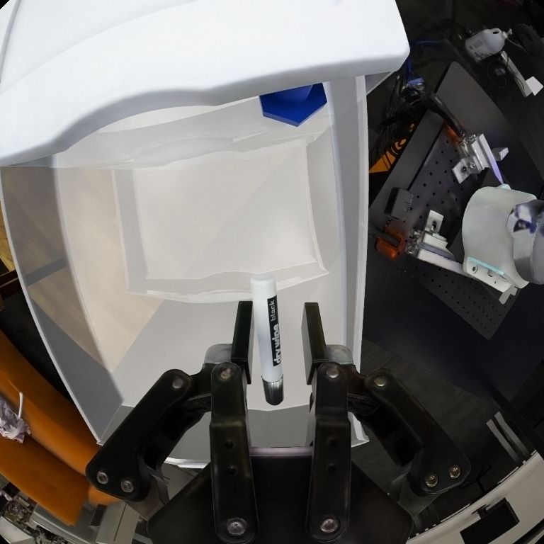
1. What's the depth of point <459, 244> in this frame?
About 350 mm from the camera.
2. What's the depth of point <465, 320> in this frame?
About 479 mm from the camera.
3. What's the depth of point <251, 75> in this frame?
About 83 mm from the camera.
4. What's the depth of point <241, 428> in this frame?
About 72 mm from the camera.
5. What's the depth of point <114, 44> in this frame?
About 72 mm from the camera.
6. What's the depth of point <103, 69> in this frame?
About 76 mm from the camera.
